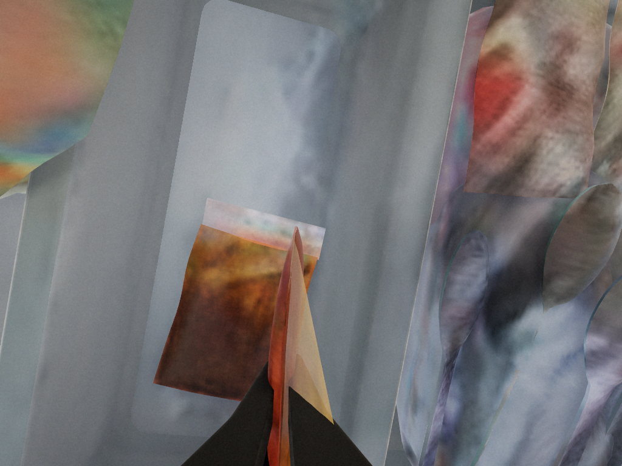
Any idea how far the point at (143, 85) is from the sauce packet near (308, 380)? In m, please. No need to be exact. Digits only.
0.13
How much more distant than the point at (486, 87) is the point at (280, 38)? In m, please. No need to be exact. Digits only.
0.06
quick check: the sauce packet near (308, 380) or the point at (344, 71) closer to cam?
sauce packet near (308, 380)
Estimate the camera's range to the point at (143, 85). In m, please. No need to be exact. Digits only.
0.15
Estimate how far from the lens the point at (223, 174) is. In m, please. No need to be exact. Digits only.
0.19
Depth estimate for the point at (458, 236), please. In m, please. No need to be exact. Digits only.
0.15
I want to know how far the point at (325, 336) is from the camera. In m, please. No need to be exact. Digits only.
0.17
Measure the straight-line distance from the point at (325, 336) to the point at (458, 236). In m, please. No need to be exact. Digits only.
0.07
